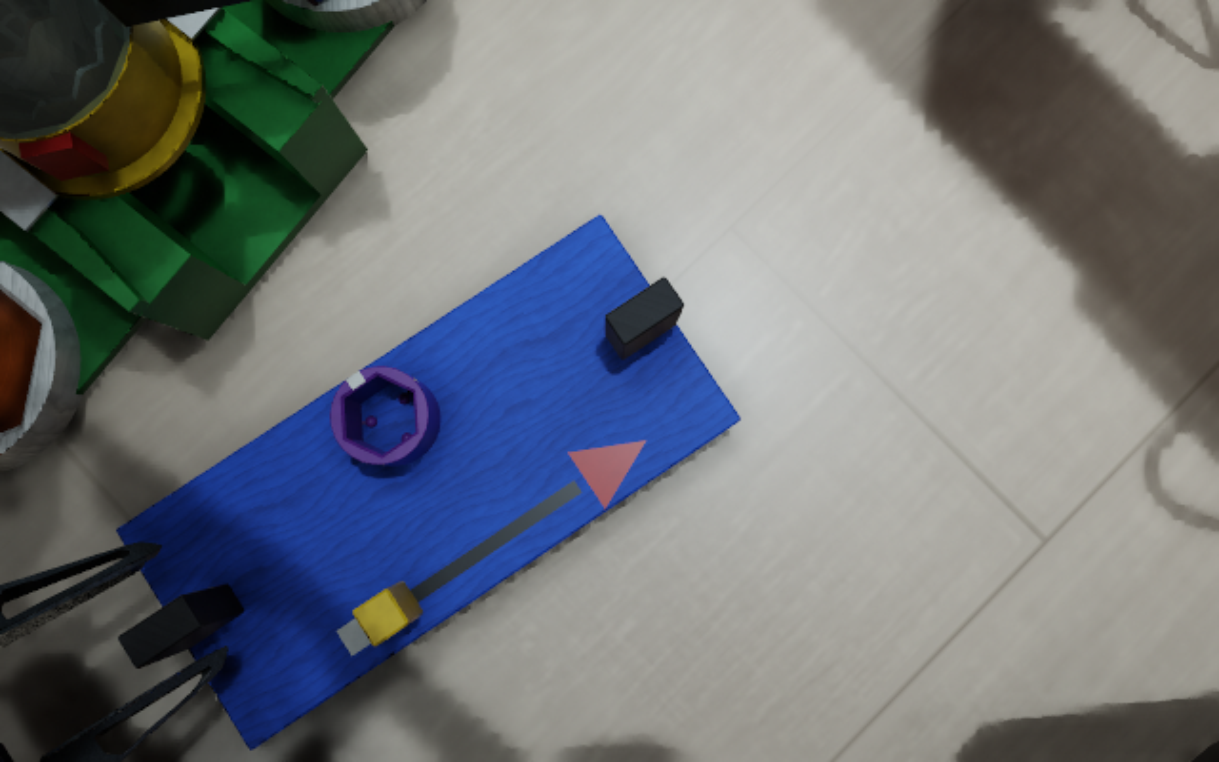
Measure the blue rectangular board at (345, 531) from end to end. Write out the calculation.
Physical size: about 24.0 cm
Endpoints: (145, 666), (683, 303)
Size in the image = sqrt((683 - 145)^2 + (666 - 303)^2) = 649 px
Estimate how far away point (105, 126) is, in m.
0.342
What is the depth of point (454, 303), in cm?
44.0
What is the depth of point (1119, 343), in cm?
43.9
